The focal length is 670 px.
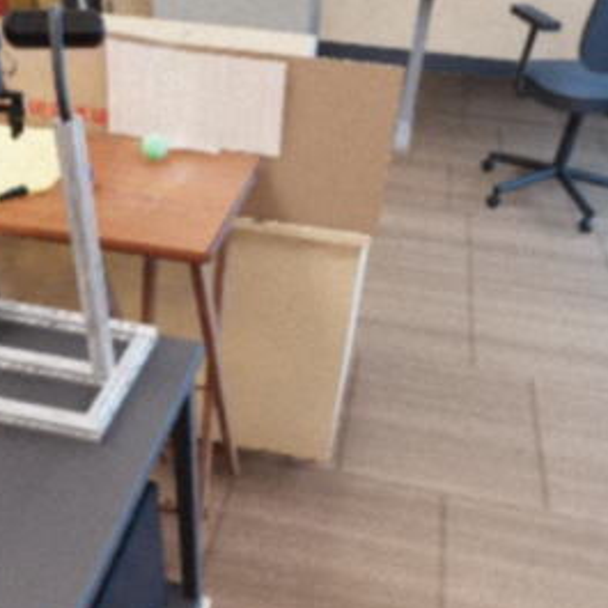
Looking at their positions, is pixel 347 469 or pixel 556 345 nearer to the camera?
pixel 347 469

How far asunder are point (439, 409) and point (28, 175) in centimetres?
122.4

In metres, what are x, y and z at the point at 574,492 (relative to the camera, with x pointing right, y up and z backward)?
(0.655, -0.461, -1.634)

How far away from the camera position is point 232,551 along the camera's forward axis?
1.402 metres

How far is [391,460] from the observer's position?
5.473 ft

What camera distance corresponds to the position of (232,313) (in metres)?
1.378

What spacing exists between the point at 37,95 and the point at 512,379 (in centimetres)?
144.2

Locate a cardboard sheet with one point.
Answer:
(333, 141)

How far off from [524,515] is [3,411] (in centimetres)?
126.6

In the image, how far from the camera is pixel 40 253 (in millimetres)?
1375

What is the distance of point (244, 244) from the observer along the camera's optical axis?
1.284 metres

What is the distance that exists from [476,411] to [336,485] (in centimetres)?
48.9

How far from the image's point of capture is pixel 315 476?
1.602 m

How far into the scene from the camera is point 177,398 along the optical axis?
2.513ft

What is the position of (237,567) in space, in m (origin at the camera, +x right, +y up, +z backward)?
(-0.141, -0.563, -1.370)

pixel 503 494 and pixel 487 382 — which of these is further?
pixel 487 382

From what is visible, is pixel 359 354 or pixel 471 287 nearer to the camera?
pixel 359 354

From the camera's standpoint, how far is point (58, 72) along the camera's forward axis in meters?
0.578
